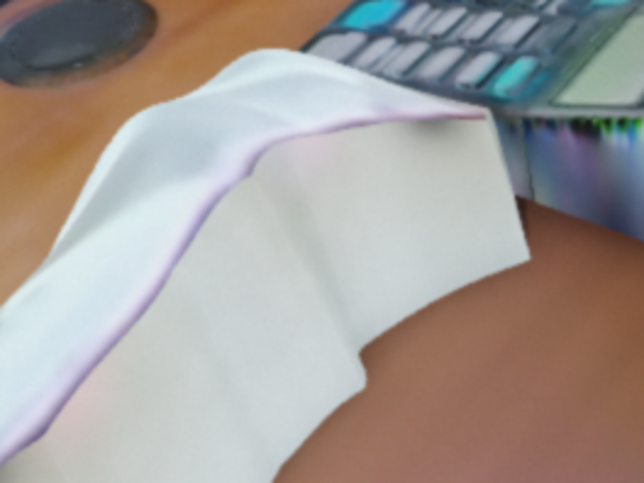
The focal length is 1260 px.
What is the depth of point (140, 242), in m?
0.294
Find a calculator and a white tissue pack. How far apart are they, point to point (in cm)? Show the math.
Calculator: pixel (620, 71), depth ~ 33.5 cm
White tissue pack: pixel (96, 413), depth ~ 25.9 cm
Offset across the image ~ 14.1 cm
Depth offset = 33.5 - 25.9 = 7.6 cm
Total distance = sqrt(offset across the image**2 + depth offset**2) = sqrt(14.1**2 + 7.6**2) = 16.0 cm
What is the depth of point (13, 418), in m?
0.257
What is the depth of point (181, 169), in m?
0.306
